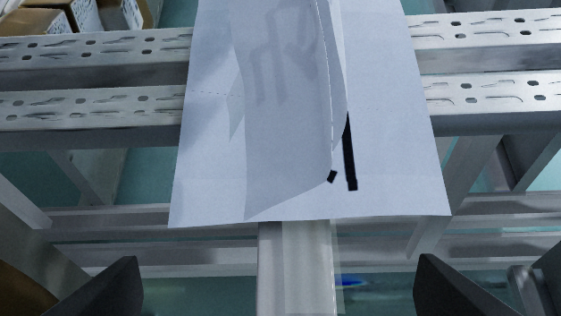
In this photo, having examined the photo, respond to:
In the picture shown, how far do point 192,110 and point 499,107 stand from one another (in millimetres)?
270

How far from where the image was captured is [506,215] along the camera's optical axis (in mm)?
691

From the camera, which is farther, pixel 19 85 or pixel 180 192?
pixel 19 85

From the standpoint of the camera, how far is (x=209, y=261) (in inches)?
28.72

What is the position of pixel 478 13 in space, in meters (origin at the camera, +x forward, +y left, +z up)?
(0.418, -0.194, 0.141)

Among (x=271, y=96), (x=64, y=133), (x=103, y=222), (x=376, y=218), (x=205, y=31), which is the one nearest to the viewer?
(x=271, y=96)

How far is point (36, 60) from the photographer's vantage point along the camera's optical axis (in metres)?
0.42

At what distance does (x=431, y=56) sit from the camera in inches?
15.82

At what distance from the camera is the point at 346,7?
428 millimetres

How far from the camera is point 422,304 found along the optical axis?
4.15 inches

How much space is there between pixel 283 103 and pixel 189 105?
0.15 m

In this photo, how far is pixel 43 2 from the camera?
1.742ft

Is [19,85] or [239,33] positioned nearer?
[239,33]

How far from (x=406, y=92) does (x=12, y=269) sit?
375 millimetres

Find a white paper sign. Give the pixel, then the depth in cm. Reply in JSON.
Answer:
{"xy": [288, 164], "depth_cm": 23.6}

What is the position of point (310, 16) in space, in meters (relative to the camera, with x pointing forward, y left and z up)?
(0.256, -0.018, 0.085)

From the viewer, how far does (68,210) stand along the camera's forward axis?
74.8 centimetres
